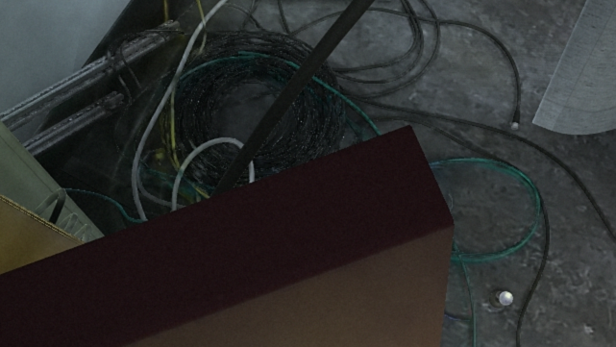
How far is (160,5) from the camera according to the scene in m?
1.740

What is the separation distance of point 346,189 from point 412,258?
0.065 feet

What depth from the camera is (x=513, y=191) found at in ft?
5.252

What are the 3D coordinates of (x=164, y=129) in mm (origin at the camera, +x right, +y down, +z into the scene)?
(-270, -83, 1677)

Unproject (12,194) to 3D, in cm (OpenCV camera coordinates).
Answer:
(-33.6, 2.4, 100.4)

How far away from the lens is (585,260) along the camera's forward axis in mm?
1543

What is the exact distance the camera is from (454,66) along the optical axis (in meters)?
1.705

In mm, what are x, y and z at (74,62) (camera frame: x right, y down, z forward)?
(-412, -195, 1568)

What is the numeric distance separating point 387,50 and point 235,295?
159.9 cm

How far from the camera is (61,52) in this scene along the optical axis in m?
1.516

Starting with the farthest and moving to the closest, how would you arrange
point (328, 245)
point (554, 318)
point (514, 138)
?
point (514, 138)
point (554, 318)
point (328, 245)

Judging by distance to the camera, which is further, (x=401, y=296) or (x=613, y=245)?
(x=613, y=245)

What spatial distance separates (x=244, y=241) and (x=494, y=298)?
1.413 meters

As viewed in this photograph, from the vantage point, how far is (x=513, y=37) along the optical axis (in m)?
1.719

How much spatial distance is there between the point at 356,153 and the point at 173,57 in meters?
1.631

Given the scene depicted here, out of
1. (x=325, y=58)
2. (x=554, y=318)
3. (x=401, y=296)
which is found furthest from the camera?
(x=554, y=318)

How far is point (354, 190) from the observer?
0.166 meters

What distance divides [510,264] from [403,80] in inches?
15.90

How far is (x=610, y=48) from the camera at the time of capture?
132.3 cm

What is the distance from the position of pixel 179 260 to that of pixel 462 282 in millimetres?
1422

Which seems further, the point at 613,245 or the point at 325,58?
the point at 613,245

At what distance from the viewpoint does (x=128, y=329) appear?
6.26 inches

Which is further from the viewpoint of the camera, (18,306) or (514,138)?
(514,138)
